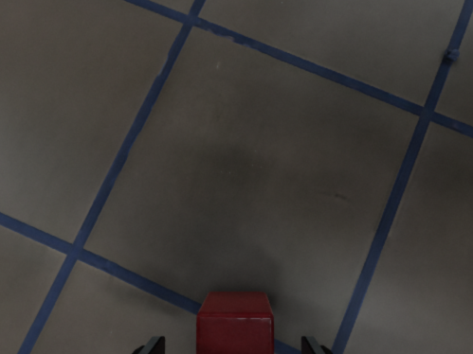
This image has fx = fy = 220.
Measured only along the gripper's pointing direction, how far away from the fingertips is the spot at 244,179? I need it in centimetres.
4.3 centimetres ahead.
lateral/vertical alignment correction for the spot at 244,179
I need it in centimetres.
Go 0.8 centimetres right and 12.0 centimetres up.
